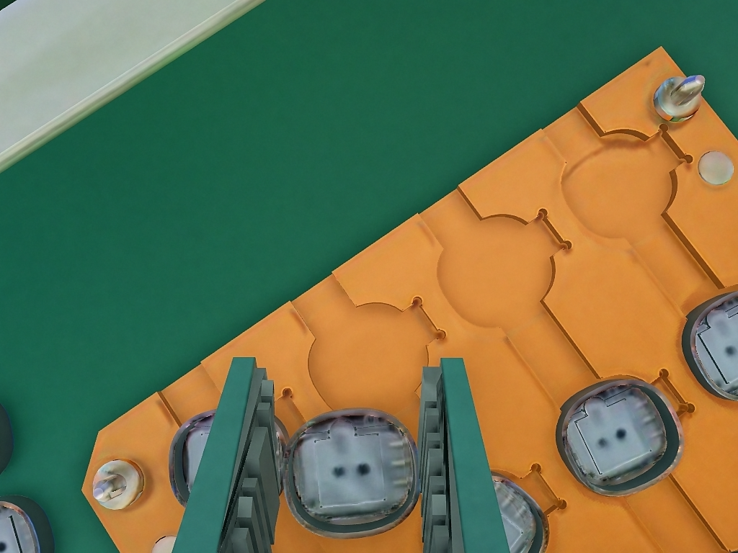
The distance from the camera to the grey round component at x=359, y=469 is 13.6 cm.
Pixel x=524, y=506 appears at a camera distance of 15.5 cm.
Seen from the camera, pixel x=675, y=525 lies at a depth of 15.6 cm.
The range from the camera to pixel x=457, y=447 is 10.0 cm.
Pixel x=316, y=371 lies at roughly 16.2 cm from the camera.
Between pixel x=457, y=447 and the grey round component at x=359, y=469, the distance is 4.2 cm.
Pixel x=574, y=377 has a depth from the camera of 16.2 cm.
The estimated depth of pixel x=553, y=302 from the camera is 16.1 cm.
